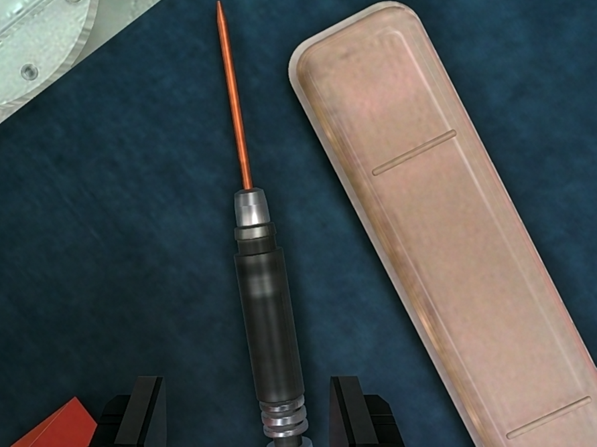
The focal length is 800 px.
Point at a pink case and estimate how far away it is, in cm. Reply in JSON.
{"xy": [477, 245], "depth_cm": 26.0}
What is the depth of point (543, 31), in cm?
27.9
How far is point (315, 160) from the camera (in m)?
0.29
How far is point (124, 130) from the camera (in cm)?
29.1
